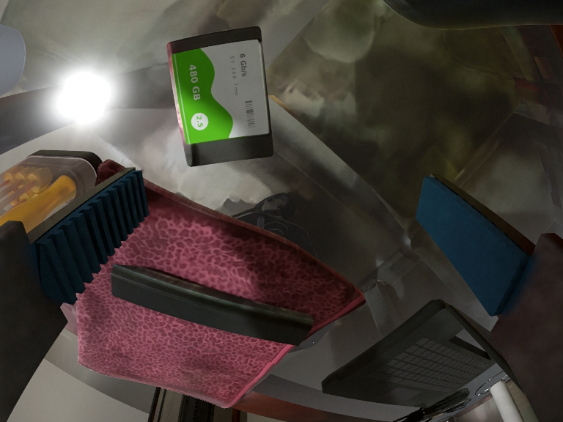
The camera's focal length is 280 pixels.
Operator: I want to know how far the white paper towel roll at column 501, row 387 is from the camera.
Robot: 0.492 meters, roughly.
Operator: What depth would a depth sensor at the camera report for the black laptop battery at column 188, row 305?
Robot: I'd say 0.246 meters.
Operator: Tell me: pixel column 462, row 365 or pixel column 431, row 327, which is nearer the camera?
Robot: Going with pixel column 431, row 327.
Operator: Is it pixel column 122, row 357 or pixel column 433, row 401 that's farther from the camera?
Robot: Pixel column 433, row 401 is the more distant one.
